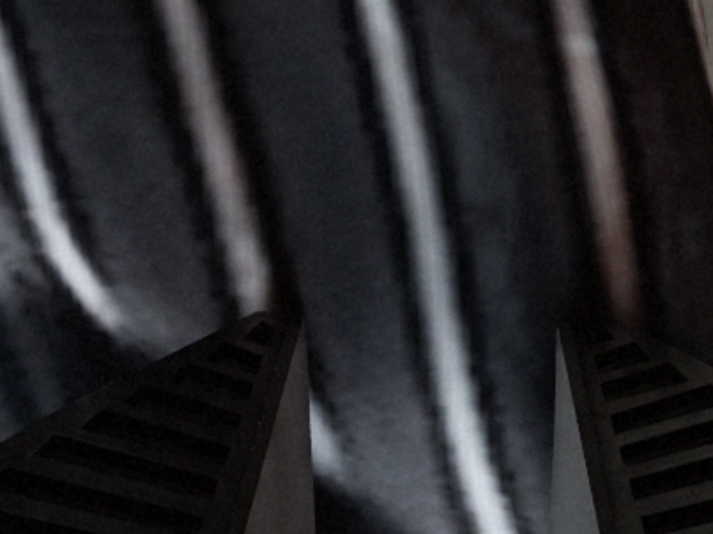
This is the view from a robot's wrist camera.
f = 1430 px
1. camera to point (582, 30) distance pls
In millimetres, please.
115 mm, roughly.
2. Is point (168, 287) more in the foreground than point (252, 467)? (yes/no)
No.
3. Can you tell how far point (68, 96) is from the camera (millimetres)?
I'd estimate 120 mm.
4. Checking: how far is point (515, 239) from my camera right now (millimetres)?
Somewhere near 119 mm.
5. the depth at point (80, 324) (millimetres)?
Somewhere near 132 mm.
